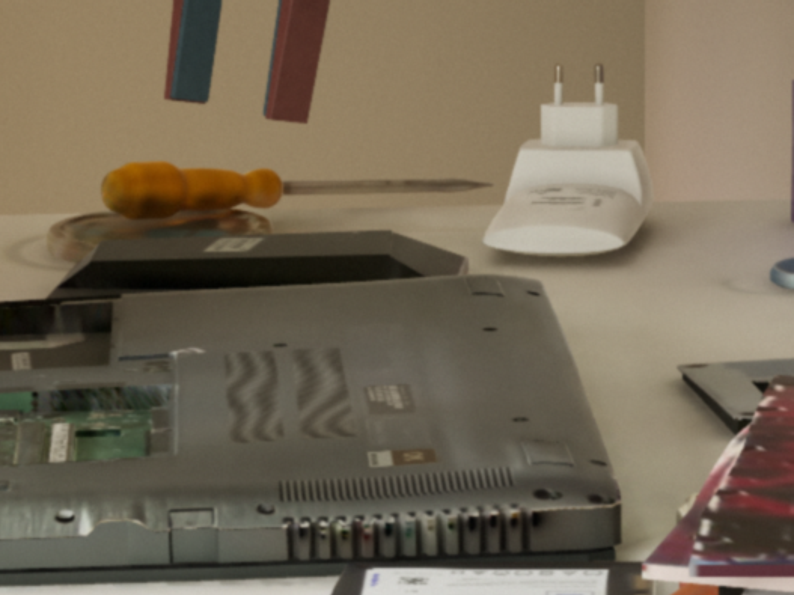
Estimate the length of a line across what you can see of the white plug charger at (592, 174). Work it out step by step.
True size ≈ 6.4 cm
Opposite edges: (521, 145), (653, 199)
Size in pixels = √((653 - 521)² + (199 - 145)²) = 143 px
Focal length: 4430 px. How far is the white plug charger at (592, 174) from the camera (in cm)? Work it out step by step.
Distance from the camera = focal length × true size / size in pixels = 4430 × 6.4 / 143 = 198.3 cm
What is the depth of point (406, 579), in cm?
140.6
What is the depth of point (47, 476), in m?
1.487
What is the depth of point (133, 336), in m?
1.701
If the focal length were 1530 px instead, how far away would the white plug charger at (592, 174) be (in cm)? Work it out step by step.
Distance from the camera = focal length × true size / size in pixels = 1530 × 6.4 / 143 = 68.5 cm
